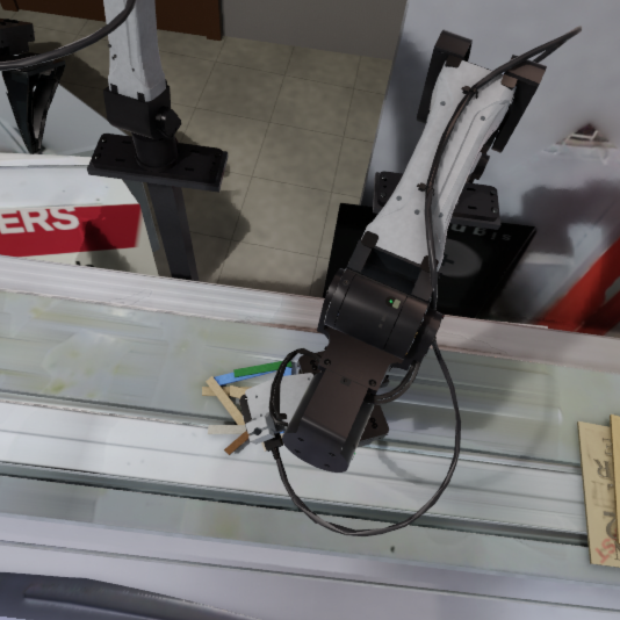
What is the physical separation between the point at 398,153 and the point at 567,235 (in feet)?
1.682

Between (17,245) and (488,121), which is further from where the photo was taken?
(17,245)

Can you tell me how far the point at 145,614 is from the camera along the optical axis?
63.3cm

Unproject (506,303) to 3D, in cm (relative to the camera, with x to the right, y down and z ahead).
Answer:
(65.4, -2.1, 177.5)

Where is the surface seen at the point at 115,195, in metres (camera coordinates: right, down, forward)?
(-0.495, -0.292, 1.383)

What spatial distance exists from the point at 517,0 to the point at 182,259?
0.810 meters

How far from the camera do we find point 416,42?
112.3 centimetres

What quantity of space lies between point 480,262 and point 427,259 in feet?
4.285

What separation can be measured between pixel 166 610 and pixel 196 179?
0.603 meters

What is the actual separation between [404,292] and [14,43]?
369mm

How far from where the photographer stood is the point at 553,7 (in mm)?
996

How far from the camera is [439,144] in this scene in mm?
410

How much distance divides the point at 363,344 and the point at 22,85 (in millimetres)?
339

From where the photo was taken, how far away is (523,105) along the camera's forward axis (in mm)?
451

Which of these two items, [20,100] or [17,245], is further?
[17,245]

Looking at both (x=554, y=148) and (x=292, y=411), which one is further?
(x=554, y=148)

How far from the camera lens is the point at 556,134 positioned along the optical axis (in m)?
1.217

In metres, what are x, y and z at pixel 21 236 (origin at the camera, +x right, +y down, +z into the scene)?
(-0.743, -0.190, 1.405)

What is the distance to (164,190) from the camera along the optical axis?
0.913 m

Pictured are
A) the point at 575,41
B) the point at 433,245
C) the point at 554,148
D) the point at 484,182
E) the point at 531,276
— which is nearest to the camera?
the point at 433,245

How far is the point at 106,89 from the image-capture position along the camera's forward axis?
2.399 ft

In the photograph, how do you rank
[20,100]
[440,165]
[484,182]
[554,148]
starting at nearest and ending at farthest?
[440,165] → [20,100] → [554,148] → [484,182]

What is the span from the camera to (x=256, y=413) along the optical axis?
524mm
